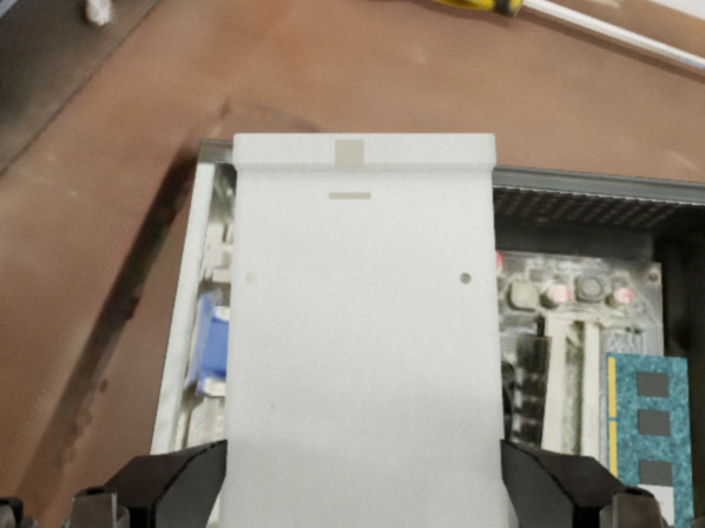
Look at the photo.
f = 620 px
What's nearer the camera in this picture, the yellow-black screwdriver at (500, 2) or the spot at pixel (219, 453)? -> The spot at pixel (219, 453)
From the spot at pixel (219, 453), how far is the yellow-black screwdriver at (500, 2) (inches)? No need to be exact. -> 9 inches
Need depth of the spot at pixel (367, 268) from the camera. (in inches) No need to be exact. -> 7 inches
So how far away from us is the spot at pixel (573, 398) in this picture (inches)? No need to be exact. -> 9 inches
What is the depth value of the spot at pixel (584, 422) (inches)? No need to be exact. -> 9 inches
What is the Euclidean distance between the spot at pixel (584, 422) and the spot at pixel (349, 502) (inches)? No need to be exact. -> 4 inches
